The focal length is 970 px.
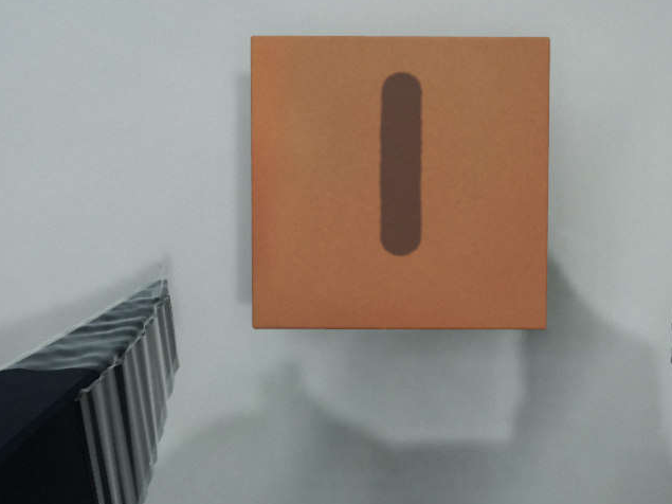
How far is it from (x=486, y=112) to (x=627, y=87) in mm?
63

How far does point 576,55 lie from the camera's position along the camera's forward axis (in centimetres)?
21.0

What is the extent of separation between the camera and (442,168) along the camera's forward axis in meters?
0.163

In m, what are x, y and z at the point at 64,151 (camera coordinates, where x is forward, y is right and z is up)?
(0.212, -0.059, 0.022)

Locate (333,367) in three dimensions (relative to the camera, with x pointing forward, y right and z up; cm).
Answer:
(21.5, 0.0, -2.6)

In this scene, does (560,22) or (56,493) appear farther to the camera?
(560,22)

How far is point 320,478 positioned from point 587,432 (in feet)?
0.198

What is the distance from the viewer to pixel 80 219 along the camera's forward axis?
213mm

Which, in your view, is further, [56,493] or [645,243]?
[645,243]

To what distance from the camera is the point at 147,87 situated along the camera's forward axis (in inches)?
8.32

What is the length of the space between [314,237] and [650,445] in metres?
0.101

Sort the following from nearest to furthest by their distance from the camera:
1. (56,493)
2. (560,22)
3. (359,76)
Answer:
(56,493), (359,76), (560,22)

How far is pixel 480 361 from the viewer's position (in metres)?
0.214

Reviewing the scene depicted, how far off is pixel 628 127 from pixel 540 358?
5.4cm

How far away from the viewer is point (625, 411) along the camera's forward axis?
0.705 ft

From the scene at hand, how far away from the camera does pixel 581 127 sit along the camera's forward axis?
21.1 centimetres

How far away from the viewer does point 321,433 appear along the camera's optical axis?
216mm
